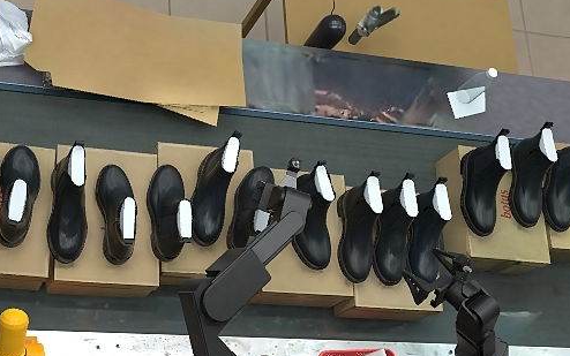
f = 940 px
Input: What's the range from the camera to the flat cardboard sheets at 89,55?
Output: about 8.0 feet
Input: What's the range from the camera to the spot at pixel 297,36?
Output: about 10.0 feet
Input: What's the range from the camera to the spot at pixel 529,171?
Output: about 8.9 feet
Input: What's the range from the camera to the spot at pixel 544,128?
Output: about 8.8 feet
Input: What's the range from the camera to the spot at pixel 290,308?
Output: about 8.2 feet
